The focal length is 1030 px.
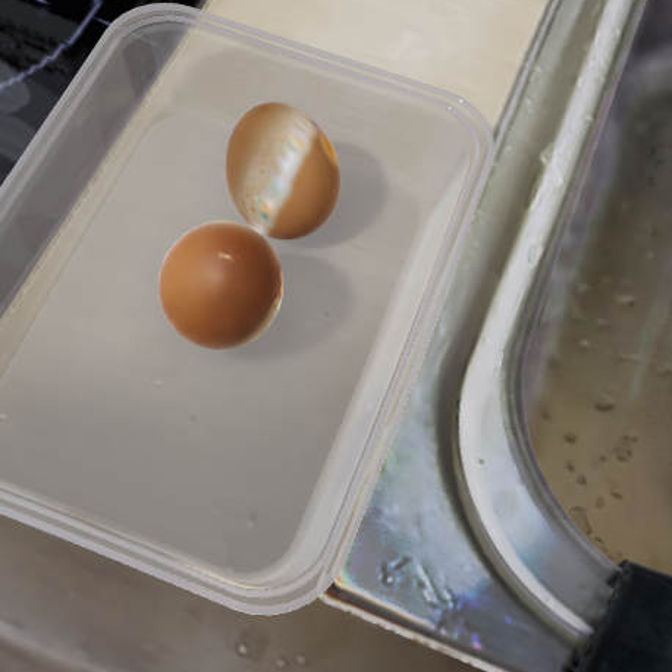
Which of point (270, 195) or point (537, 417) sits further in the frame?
point (537, 417)

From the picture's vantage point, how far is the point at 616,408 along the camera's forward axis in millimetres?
554

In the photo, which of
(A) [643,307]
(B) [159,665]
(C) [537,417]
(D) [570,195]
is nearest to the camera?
(B) [159,665]

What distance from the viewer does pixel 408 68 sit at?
0.447 m

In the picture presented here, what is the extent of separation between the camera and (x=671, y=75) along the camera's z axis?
2.163 feet

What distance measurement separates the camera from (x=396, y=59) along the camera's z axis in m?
0.448

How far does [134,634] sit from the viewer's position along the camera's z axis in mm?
326

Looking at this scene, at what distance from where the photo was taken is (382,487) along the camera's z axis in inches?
13.92

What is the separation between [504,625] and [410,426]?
0.075 metres

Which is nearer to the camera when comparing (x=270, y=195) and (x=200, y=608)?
(x=200, y=608)

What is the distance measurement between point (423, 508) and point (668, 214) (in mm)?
343

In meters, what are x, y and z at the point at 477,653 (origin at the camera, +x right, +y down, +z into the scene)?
(0.045, 0.102, 0.331)

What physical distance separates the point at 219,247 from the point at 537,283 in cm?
13.8

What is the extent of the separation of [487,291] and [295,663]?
156 mm

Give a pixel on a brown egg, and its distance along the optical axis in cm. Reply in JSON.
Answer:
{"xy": [214, 289], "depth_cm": 33.3}

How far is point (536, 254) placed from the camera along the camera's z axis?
41.1 cm

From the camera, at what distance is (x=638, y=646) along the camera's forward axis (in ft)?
1.092

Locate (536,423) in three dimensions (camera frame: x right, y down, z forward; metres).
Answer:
(0.106, 0.046, 0.544)
